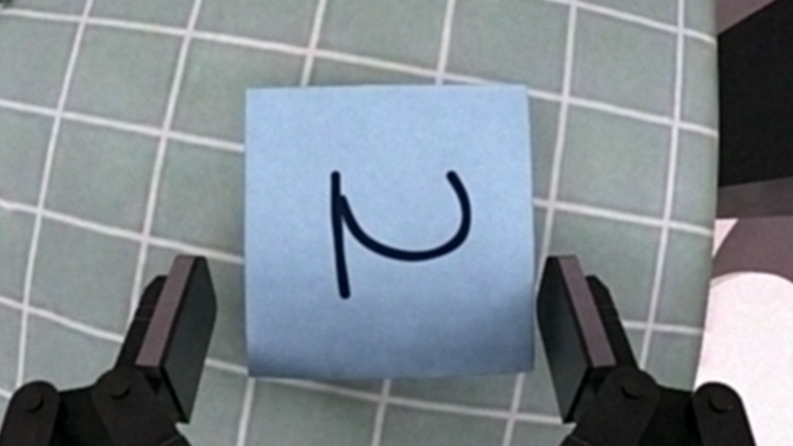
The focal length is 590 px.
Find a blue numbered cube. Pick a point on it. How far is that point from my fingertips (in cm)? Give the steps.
Where the fingertips would meet: pixel (376, 267), depth ≈ 15.1 cm
Blue numbered cube: pixel (424, 261), depth ≈ 13.4 cm
Ahead = object depth − fingertip depth = 13.4 − 15.1 = -1.7 cm
Right of the fingertips ≈ 1.1 cm
Down from the fingertips ≈ -0.5 cm
Straight-line distance = √(ahead² + right² + down²) = √((-1.7)² + 1.1² + (-0.5)²) = 2.1 cm
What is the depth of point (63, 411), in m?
0.098
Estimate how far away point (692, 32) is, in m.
0.211
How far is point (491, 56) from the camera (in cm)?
20.9
